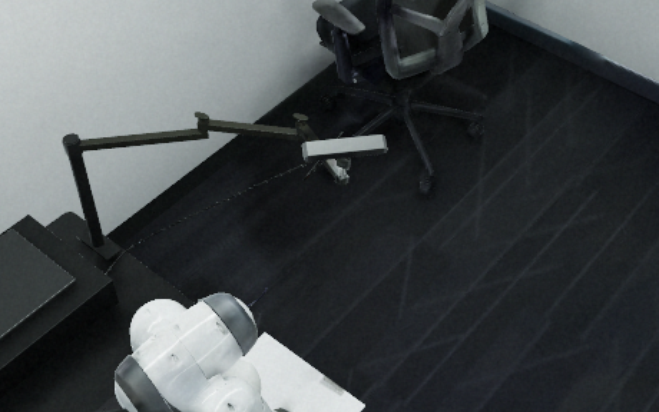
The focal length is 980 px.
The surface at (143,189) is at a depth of 3.58 m.
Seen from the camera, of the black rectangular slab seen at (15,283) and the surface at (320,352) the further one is the surface at (320,352).
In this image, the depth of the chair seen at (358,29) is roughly 3.31 m.
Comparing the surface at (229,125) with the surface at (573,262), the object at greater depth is the surface at (573,262).
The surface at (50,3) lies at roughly 2.79 m from the camera.
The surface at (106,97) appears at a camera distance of 3.17 m.
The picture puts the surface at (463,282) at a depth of 3.51 m.
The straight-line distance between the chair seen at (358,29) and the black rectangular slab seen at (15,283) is 1.53 m.
